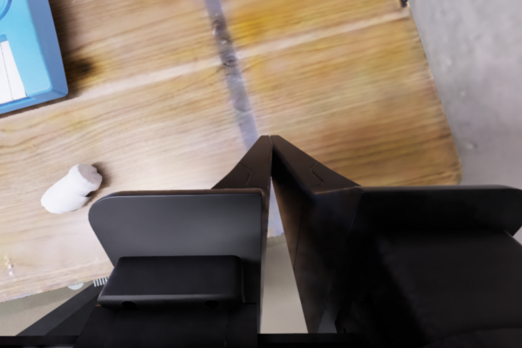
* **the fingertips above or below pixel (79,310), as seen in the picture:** above
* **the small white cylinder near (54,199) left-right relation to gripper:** left
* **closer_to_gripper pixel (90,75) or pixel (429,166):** pixel (429,166)
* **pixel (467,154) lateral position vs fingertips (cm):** right: 23.1
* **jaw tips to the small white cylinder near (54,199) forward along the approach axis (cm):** 8.6
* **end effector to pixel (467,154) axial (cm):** 11.7
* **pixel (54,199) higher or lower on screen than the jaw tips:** lower
